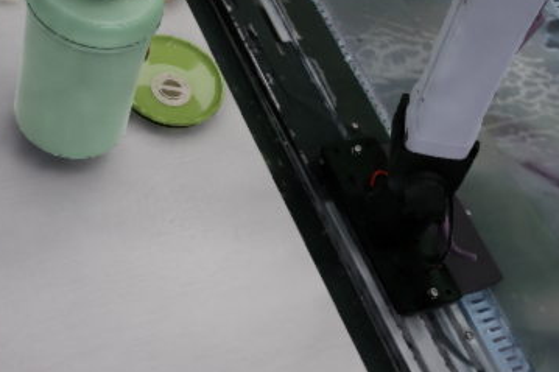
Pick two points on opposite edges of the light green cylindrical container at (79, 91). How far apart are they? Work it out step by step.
Real size ≈ 10.1 cm
Endpoints: (18, 76), (132, 104)
Size in the image = sqrt((132 - 18)^2 + (104 - 76)^2) = 117 px
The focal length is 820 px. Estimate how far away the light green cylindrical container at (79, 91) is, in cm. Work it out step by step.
Distance = focal length * real size / size in the image = 820 * 10.1 / 117 = 70.8 cm
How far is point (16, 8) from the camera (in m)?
0.864
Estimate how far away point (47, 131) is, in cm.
73.0
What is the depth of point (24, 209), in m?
0.758
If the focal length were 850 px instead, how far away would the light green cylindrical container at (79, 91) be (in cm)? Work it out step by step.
Distance = focal length * real size / size in the image = 850 * 10.1 / 117 = 73.4 cm
